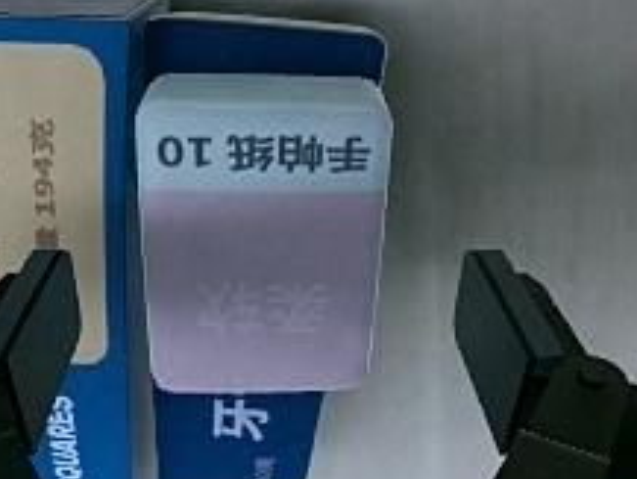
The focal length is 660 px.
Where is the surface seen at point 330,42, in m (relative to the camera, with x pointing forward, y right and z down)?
(0.141, 0.003, -0.044)

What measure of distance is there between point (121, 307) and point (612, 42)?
0.164 meters

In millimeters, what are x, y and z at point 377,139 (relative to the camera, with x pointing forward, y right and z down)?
(130, 12, -20)

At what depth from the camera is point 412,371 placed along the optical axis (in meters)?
0.242

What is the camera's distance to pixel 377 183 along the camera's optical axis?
135mm

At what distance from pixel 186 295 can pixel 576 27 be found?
138mm

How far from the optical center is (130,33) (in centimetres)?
12.7

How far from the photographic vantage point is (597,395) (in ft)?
0.288

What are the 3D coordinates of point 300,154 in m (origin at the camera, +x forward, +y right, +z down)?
(0.130, -0.003, -0.017)

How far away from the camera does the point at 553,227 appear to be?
217mm

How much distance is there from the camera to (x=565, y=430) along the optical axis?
82 mm

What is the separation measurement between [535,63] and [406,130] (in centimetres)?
4.5

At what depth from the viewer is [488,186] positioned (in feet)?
0.678

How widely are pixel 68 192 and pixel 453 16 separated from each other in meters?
0.117

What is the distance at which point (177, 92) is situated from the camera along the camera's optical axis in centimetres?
12.7

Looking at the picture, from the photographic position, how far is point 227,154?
0.128 meters
